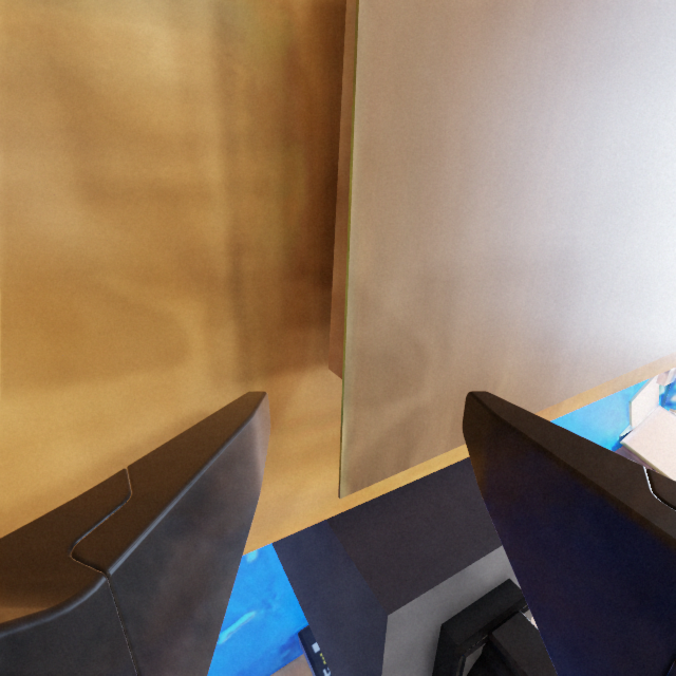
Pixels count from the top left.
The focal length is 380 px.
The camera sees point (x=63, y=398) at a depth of 3.2 in.
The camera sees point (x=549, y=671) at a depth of 7.6 in.
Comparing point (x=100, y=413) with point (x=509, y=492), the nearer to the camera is point (x=509, y=492).
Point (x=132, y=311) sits 3.3 in from the camera.
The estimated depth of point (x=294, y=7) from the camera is 3.1 in.
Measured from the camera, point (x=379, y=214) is 2.7 in away.
